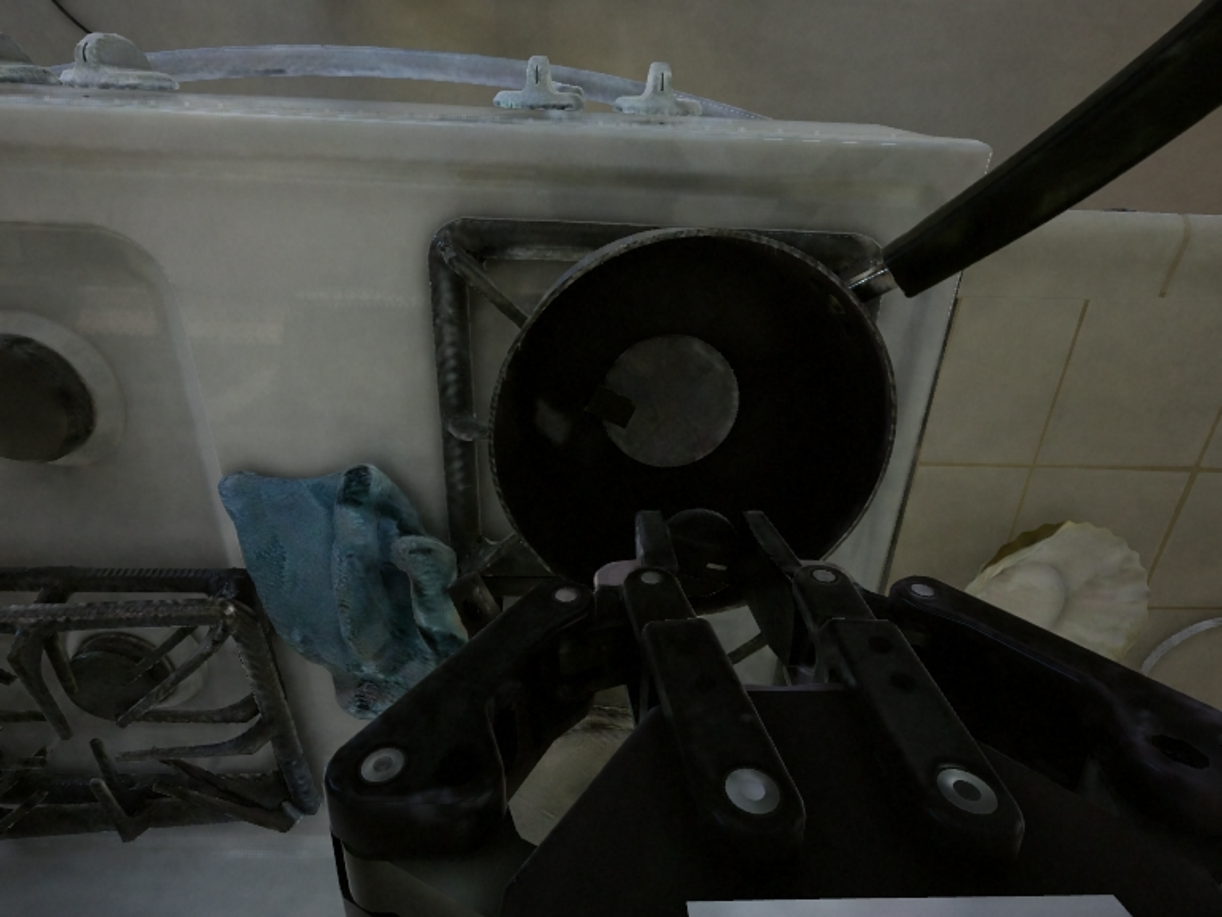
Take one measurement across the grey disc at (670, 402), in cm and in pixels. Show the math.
True size ~ 7.9 cm
Edge pixels: (670, 334), (670, 466)
Apparent size = 466 - 334 = 132 px
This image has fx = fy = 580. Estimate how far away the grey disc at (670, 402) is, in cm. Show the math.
Depth = focal length * true size / apparent size = 580 * 7.9 / 132 = 34.7 cm
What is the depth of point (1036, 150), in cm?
20.1
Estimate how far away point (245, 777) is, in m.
0.489
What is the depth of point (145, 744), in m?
0.502
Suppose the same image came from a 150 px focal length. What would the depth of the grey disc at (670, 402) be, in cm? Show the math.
Depth = focal length * true size / apparent size = 150 * 7.9 / 132 = 9.0 cm
